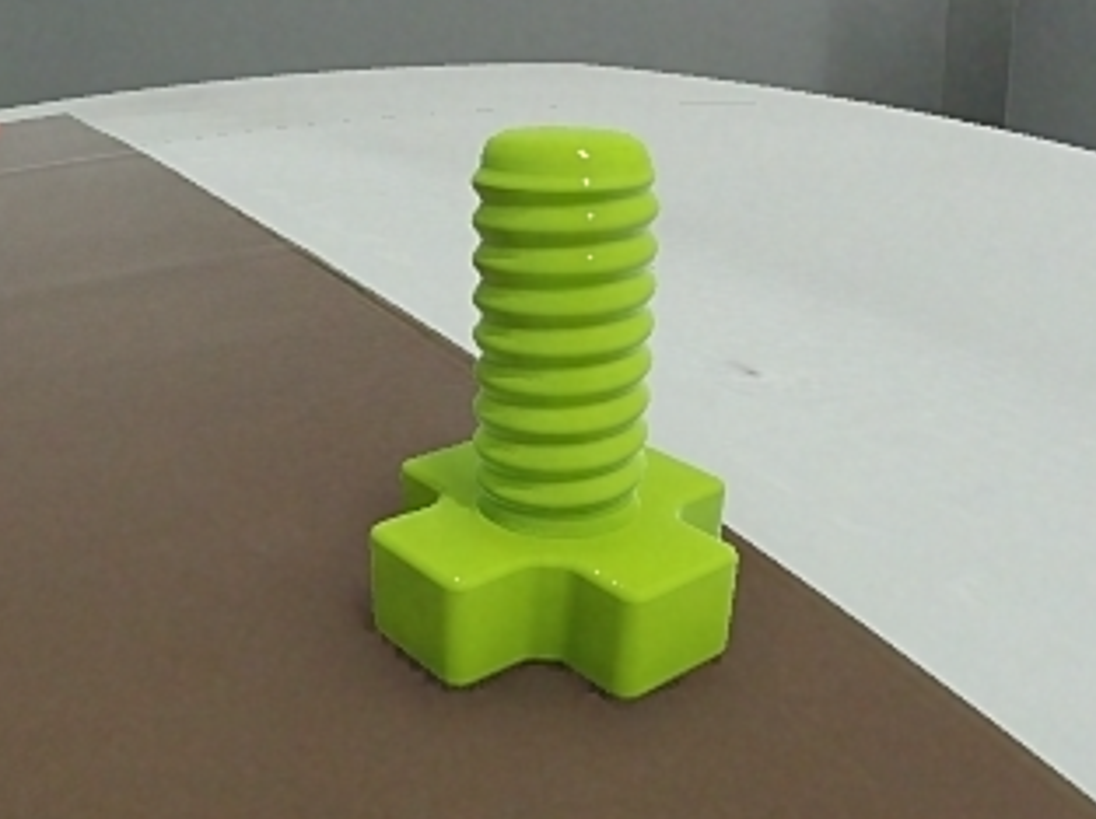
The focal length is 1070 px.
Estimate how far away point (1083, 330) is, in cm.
25.4
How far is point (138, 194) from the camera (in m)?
0.445
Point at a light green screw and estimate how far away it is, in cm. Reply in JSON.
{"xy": [607, 519], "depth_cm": 11.9}
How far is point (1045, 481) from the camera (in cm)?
16.8
